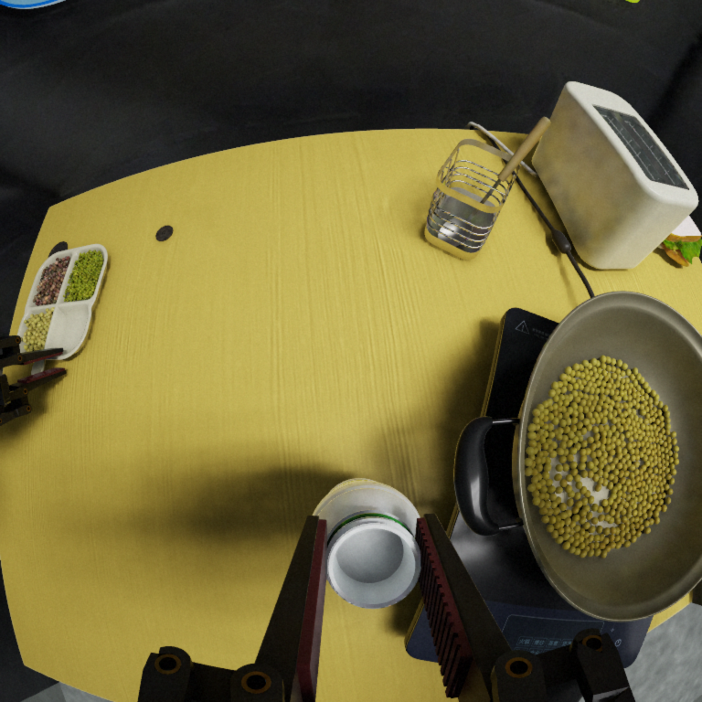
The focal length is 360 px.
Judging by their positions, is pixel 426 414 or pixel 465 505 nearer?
pixel 465 505

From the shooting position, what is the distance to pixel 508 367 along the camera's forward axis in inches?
11.98

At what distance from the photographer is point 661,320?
0.805 ft

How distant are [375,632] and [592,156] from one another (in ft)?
1.844

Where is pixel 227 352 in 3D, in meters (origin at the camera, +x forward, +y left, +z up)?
(0.367, 0.131, -0.001)

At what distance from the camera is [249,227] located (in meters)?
0.422

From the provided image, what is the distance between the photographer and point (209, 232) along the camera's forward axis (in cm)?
42.2

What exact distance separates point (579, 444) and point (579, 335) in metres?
0.098

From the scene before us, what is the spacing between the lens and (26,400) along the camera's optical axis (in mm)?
281

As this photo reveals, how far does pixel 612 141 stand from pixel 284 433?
1.552 feet

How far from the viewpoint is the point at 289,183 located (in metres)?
0.447

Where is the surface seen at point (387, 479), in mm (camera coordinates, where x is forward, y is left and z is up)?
(322, -34, -120)

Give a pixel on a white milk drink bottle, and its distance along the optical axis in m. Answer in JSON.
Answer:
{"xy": [355, 516], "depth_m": 0.130}

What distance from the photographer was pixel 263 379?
356 millimetres

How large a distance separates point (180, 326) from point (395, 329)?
239mm

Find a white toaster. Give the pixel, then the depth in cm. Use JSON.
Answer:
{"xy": [590, 168], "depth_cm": 32.7}

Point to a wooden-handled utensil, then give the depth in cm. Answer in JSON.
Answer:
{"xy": [537, 134], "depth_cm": 29.8}

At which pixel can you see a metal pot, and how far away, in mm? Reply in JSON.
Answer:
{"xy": [615, 588], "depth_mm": 199}

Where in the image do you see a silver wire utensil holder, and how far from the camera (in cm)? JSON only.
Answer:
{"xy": [448, 206], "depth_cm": 42.4}

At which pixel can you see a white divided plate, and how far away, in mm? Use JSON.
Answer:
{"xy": [69, 329], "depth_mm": 376}

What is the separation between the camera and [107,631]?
0.255 m

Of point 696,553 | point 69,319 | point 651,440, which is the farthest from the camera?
point 69,319

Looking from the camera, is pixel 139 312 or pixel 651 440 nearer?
pixel 651 440
